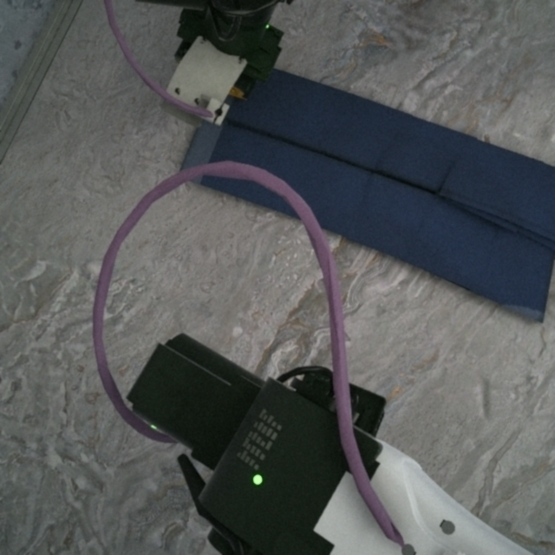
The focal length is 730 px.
Prompt: So how far away from us is the surface at [193, 511] in this picture?
(A) 727 mm
(B) 1545 mm
(C) 3286 mm
(D) 6988 mm
Response: A

Prompt: how far apart the surface at [277, 492] and the surface at [401, 207]
(A) 1466 mm
(B) 834 mm
(C) 270 mm
(D) 474 mm
Response: D

Prompt: camera to the surface at [58, 417] distance pls
(A) 365 mm
(B) 764 mm
Response: B

Prompt: Give the depth of the surface at [486, 514] relative to the camera.
(A) 1134 mm
(B) 691 mm
Response: B

Prompt: Depth-wise, the surface at [277, 492] or the surface at [75, 423]: which comes first?
(A) the surface at [277, 492]
(B) the surface at [75, 423]
Response: A

